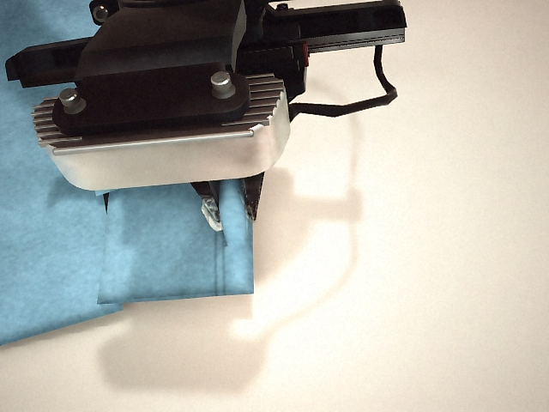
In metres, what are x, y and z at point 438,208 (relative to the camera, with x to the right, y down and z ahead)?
(0.097, 0.001, 0.342)

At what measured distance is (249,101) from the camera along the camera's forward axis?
16.7 centimetres

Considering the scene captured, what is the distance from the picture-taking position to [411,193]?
0.346 metres

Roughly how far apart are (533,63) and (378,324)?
0.711 ft

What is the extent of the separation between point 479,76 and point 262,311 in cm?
21.7

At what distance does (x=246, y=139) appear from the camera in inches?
6.59

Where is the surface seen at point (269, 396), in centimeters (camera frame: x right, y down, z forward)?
(-0.2, 9.6, 29.2)

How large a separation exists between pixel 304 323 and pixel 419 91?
174 mm

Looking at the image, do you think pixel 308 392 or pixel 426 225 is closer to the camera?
pixel 308 392

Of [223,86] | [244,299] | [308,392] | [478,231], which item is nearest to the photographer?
[223,86]

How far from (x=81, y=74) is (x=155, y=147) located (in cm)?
3.8

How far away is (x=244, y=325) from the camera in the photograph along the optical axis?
30.8 cm

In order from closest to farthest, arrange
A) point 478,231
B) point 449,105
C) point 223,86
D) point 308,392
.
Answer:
point 223,86 → point 308,392 → point 478,231 → point 449,105

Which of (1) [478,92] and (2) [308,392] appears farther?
(1) [478,92]

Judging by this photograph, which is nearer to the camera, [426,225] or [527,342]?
[527,342]

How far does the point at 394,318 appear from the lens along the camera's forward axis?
31.1cm

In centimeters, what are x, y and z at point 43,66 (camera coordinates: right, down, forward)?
(-10.3, -6.2, 25.7)

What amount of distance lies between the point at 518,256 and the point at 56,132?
26.1 centimetres

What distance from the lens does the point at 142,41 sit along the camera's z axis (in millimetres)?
188

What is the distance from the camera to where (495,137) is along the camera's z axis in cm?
36.6

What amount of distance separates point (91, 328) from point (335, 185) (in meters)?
0.159

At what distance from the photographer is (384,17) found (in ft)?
0.800

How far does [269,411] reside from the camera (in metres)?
0.288
